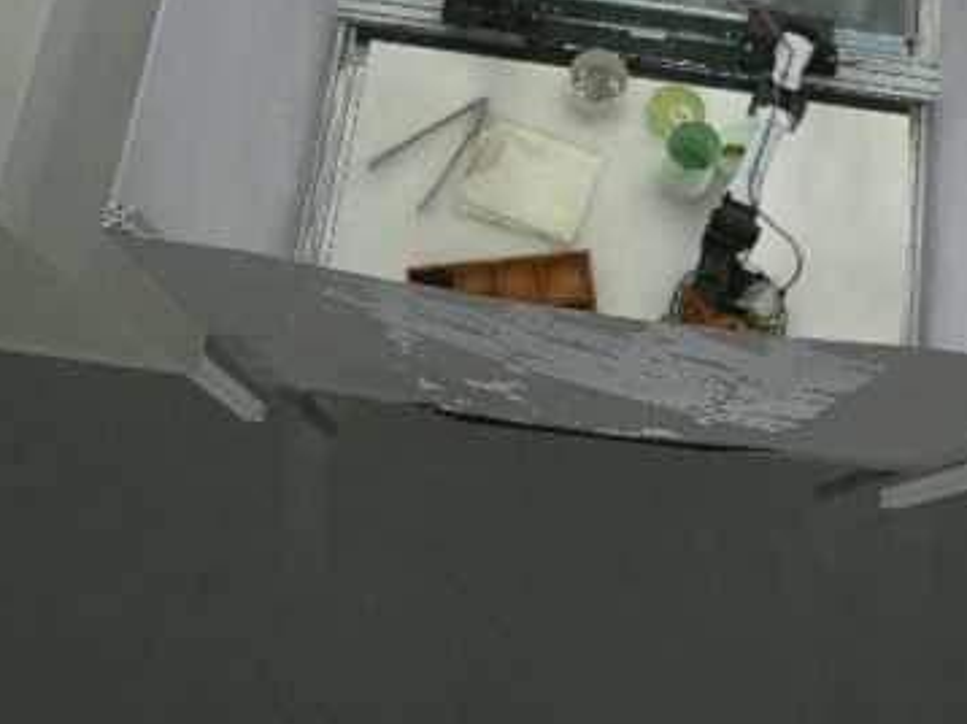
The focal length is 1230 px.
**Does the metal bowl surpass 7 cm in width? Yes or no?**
Yes.

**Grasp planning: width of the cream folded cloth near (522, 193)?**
25 cm, roughly.

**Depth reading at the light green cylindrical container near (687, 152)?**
Roughly 244 cm from the viewpoint.

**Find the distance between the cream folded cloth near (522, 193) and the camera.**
That's 238 cm.

